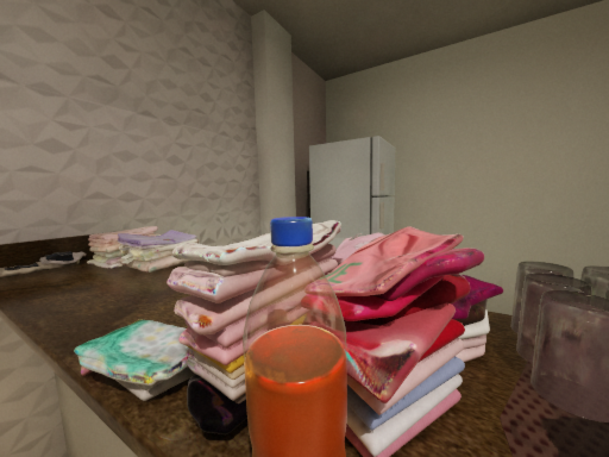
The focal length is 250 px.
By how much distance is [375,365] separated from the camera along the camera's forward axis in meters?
0.187

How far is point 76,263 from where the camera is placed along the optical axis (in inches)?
39.54

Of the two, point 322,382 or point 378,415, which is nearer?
point 322,382

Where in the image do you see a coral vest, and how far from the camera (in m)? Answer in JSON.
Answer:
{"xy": [389, 252], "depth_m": 0.278}

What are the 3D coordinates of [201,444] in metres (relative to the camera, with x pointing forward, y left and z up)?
(0.257, 0.106, -0.223)

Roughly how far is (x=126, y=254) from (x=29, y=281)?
0.907 feet

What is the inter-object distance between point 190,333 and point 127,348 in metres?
0.145

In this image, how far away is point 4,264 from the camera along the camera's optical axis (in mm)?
907

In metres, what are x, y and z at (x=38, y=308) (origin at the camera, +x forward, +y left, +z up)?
(0.599, 0.639, -0.193)

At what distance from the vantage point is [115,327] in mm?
500

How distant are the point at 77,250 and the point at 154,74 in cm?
97.5

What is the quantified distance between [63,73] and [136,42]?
40.1cm

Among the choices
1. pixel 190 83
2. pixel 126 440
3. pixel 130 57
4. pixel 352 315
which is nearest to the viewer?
pixel 352 315

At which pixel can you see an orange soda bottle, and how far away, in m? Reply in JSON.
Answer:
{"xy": [306, 401], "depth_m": 0.165}

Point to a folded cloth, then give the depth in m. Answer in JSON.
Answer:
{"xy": [98, 365], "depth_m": 0.316}

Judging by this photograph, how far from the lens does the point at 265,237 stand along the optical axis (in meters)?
0.393

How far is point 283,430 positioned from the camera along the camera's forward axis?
0.549ft

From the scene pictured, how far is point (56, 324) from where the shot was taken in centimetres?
52.0

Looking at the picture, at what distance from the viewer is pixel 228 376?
25.7cm

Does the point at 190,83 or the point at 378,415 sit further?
the point at 190,83
